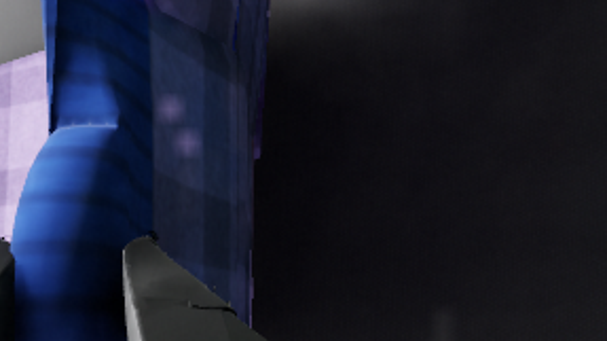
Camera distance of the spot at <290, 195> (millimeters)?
About 381 mm.

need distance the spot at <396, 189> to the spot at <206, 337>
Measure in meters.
About 0.243 m.

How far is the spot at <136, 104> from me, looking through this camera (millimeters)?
About 190 mm.

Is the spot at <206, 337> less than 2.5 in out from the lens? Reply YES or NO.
NO.

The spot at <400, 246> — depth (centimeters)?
About 35.6 cm.

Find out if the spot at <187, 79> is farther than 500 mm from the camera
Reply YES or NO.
NO.

